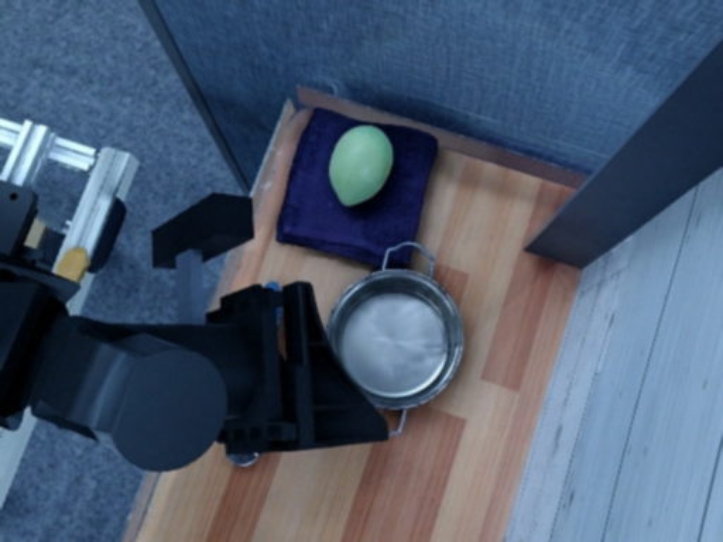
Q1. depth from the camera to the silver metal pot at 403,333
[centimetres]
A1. about 57.6 cm

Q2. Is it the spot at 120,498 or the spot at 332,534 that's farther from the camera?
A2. the spot at 120,498

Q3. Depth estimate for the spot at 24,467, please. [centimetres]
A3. about 114.6 cm

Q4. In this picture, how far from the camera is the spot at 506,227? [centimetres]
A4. about 59.3 cm

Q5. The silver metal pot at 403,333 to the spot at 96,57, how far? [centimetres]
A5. about 93.3 cm

